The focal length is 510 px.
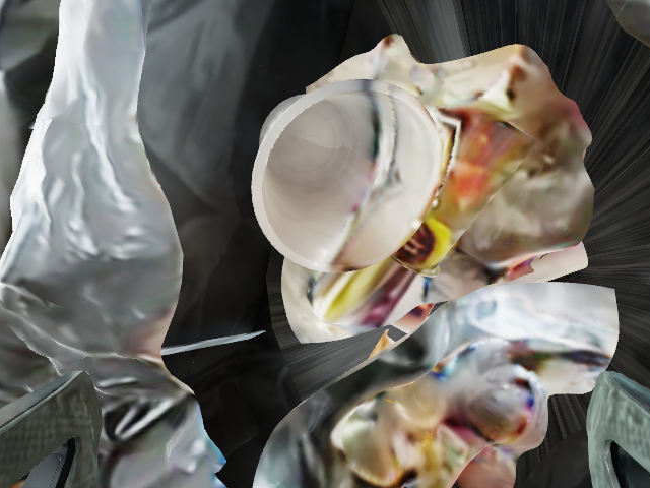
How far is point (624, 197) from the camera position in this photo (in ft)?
1.064

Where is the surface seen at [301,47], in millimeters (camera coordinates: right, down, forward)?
(-16, -134, 347)

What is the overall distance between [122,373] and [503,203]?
7.92 inches

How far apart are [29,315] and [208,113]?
0.143 m

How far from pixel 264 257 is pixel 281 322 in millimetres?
52

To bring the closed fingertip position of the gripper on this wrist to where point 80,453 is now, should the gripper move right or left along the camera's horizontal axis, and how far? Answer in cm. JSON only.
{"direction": "left", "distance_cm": 4.7}

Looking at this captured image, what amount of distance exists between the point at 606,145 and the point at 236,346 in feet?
0.966

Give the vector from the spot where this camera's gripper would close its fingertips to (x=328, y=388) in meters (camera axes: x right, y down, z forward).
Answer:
(-0.001, 0.037, 0.136)

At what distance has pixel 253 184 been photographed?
0.629 feet

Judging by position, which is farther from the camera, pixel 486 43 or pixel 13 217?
pixel 486 43

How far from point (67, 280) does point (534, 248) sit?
0.210 meters

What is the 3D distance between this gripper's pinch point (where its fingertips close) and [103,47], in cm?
13.7

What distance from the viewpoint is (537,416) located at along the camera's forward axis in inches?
10.93

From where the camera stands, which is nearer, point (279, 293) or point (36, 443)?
point (36, 443)

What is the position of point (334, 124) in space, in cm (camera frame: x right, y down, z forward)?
(0.5, -6.1, 26.0)

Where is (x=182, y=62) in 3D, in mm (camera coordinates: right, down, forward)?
(-72, -91, 258)

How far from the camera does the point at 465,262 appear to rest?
307mm

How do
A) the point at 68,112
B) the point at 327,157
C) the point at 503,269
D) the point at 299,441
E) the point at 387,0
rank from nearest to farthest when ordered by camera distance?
the point at 68,112 → the point at 299,441 → the point at 327,157 → the point at 503,269 → the point at 387,0

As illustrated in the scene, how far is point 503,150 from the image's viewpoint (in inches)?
9.29

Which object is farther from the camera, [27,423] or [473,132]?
[473,132]

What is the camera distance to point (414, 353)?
0.681ft

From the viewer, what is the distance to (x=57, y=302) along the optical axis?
193 mm

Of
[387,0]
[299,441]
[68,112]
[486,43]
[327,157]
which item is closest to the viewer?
[68,112]

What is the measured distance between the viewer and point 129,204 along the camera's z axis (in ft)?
0.583

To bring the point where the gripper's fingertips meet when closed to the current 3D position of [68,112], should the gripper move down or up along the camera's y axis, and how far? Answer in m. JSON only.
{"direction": "up", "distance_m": 0.074}

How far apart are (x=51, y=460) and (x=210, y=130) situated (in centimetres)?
22.8

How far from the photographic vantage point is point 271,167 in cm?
26.1
